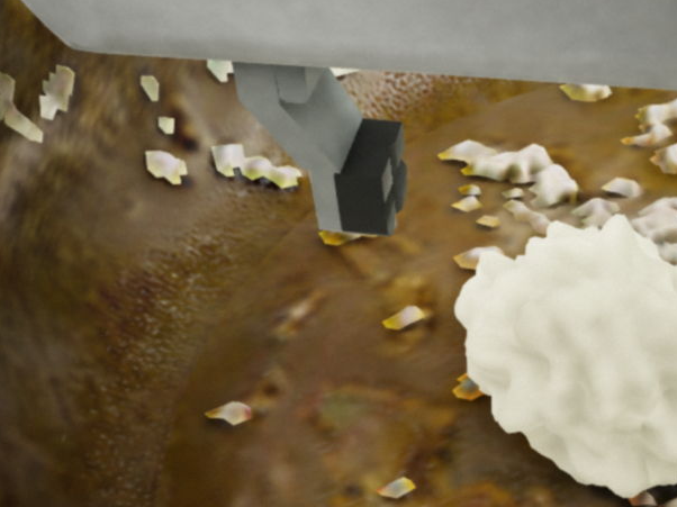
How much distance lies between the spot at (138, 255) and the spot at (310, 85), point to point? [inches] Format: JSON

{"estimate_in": 6.1}

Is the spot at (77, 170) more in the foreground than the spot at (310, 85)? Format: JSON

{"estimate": false}

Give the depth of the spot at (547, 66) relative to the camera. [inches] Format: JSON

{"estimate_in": 8.0}

